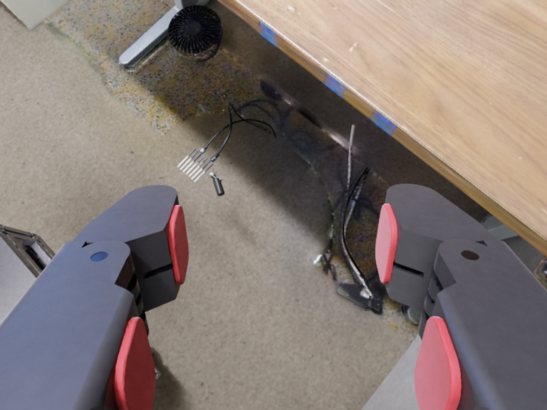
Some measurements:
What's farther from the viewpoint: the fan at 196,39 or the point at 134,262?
fan at 196,39
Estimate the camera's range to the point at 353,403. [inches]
43.2
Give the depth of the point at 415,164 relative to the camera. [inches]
50.9
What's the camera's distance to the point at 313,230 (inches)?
48.5
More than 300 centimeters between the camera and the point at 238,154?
no
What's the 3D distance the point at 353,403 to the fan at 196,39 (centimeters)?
136.5
